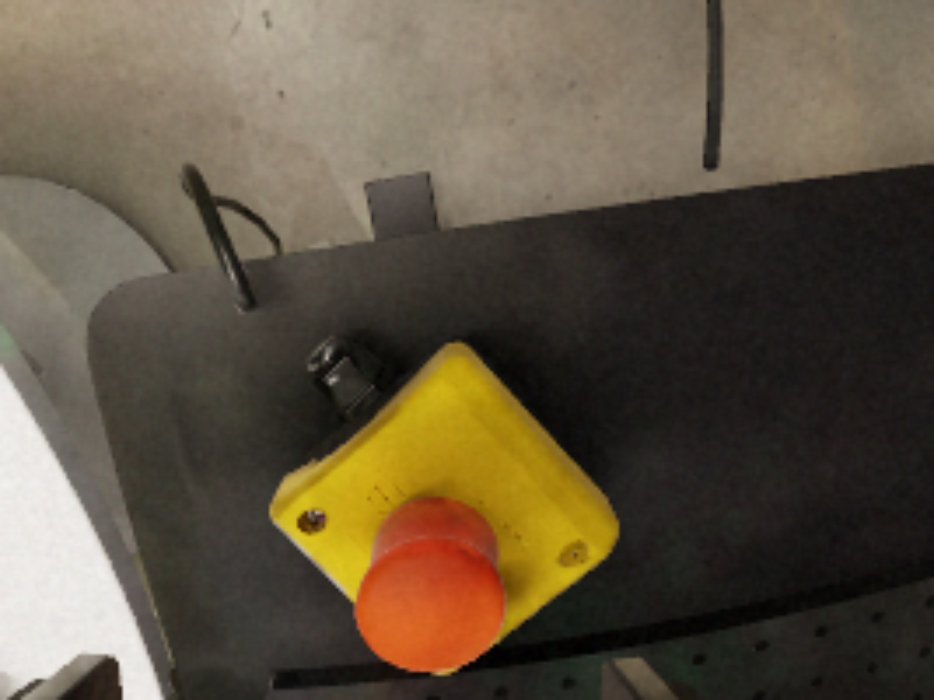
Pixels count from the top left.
How far should the jaws open to grab the emergency stop button at x=456, y=537?
Answer:
~102 millimetres
Estimate the camera's range to the emergency stop button at x=456, y=537.
Answer:
~207 millimetres
